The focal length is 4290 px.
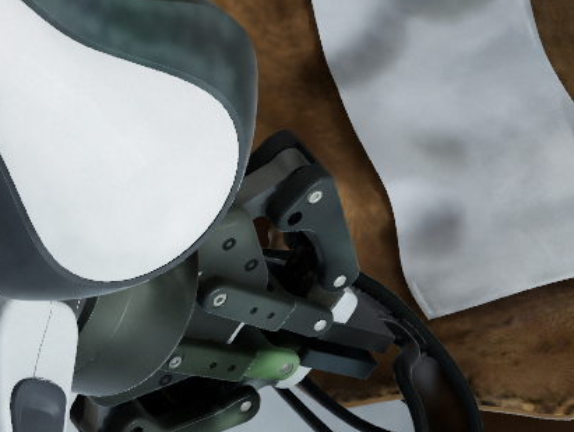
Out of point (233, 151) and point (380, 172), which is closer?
point (233, 151)

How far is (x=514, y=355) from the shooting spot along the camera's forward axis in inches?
60.00

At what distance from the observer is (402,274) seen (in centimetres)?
155.3

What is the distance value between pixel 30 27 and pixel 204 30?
0.199ft

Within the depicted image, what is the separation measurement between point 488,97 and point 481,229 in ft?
0.190

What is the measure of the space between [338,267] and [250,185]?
0.164ft

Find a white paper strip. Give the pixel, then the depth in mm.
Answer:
(458,136), 1579 mm

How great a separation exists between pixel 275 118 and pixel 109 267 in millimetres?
401

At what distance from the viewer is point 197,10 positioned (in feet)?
3.834

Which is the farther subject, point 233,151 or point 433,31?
point 433,31

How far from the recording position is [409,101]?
158.2 centimetres

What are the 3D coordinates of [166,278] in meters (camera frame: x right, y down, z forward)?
(-0.038, 0.020, 1.349)

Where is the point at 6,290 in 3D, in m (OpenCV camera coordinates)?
(-0.078, 0.020, 1.187)

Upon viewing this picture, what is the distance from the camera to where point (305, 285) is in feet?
4.699

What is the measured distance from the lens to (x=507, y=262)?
1545 millimetres

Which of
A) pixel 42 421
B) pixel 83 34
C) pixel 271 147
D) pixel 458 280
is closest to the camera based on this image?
pixel 83 34

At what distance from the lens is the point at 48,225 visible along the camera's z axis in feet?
3.808

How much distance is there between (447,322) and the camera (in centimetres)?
154.0
